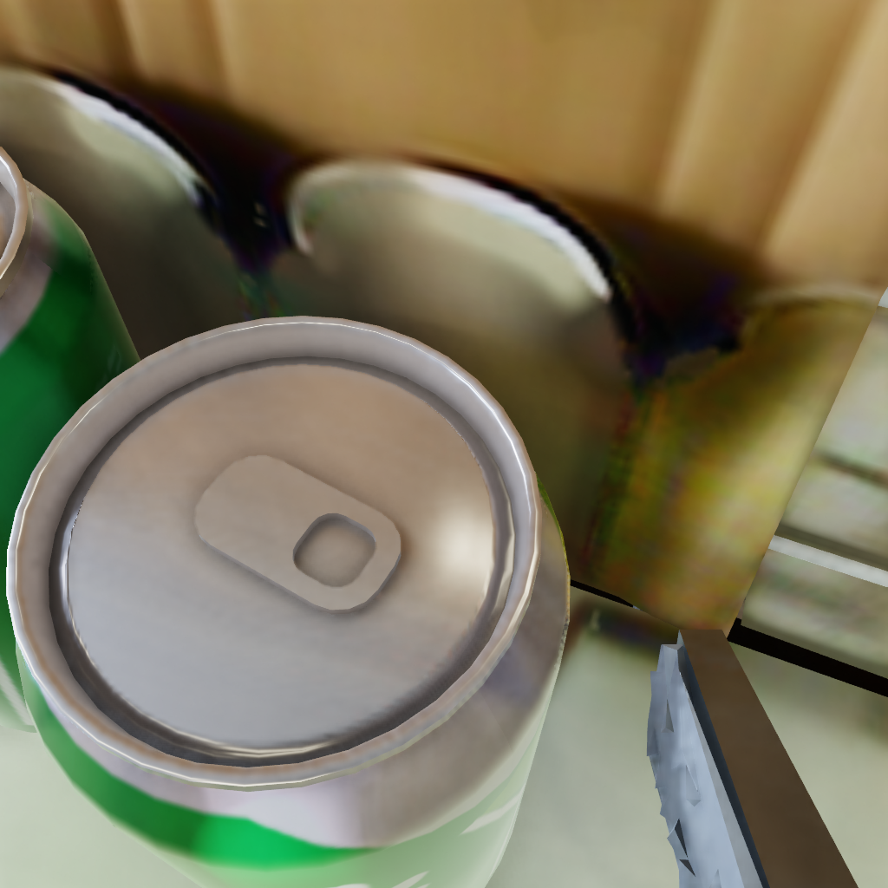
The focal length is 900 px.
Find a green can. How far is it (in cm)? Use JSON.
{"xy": [289, 687], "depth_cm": 8.5}
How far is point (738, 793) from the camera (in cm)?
7.4
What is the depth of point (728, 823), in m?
0.072
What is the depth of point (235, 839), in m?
0.084
